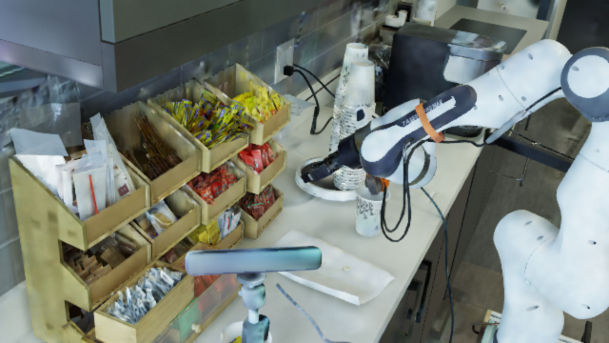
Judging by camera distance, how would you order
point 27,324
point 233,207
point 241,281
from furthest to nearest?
point 233,207, point 27,324, point 241,281

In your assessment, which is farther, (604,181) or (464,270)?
(464,270)

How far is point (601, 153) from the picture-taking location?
41.65 inches

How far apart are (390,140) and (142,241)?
0.511m

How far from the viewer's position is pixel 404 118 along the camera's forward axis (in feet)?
3.994

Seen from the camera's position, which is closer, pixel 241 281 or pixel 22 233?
pixel 241 281

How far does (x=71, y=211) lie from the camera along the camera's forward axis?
40.58 inches

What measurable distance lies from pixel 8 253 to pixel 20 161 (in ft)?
0.631

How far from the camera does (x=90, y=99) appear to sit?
4.047ft

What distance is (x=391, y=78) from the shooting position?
7.271 feet

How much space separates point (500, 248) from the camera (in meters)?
1.207

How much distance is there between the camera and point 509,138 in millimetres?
1672

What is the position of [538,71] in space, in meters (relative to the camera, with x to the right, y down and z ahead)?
(0.411, -0.175, 1.120)

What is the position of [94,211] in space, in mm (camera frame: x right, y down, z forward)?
(-350, 67, 1062)

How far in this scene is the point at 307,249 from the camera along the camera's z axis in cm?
82.7

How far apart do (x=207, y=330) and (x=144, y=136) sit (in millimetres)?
410

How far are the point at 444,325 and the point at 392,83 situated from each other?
1.084 meters
